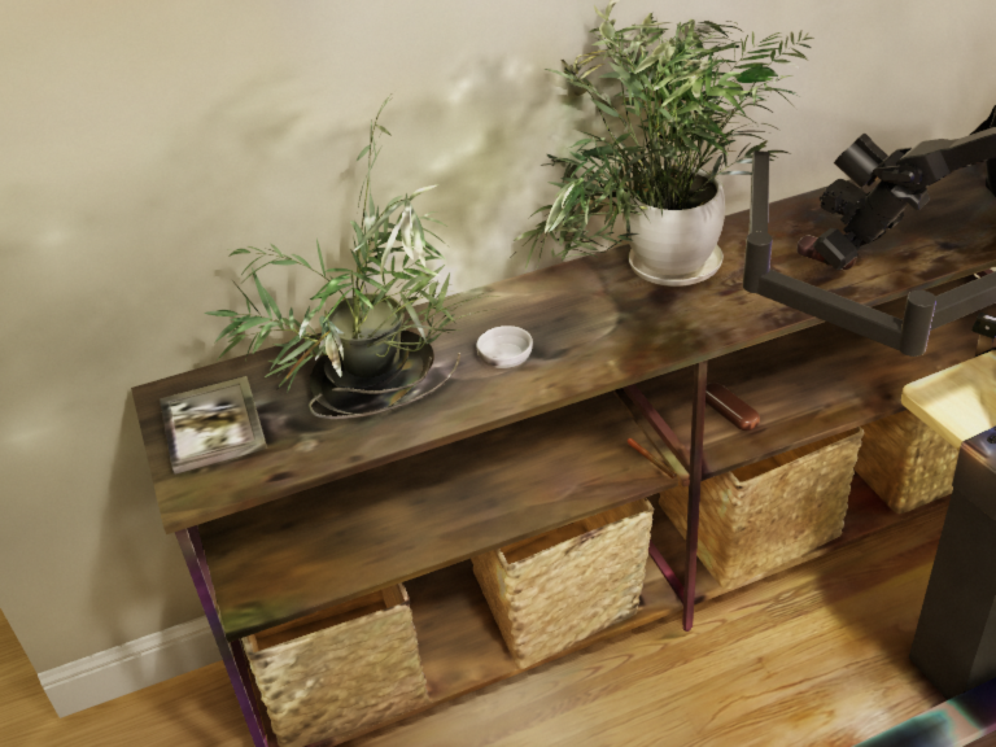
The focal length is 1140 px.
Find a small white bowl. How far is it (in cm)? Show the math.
Location: (494, 344)
Endpoints: (477, 346), (531, 346)
Apparent span = 531 - 477 = 54 px
Real span: about 9.1 cm
Distance from the camera = focal length * real span / apparent span = 1140 * 9.1 / 54 = 192.1 cm
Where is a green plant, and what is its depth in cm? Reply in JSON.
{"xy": [677, 225], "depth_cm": 193.5}
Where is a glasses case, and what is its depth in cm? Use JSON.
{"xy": [715, 396], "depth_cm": 223.5}
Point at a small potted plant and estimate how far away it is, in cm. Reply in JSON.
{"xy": [357, 320], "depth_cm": 181.5}
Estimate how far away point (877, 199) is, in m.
1.793
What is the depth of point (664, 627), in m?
2.407
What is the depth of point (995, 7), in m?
2.193
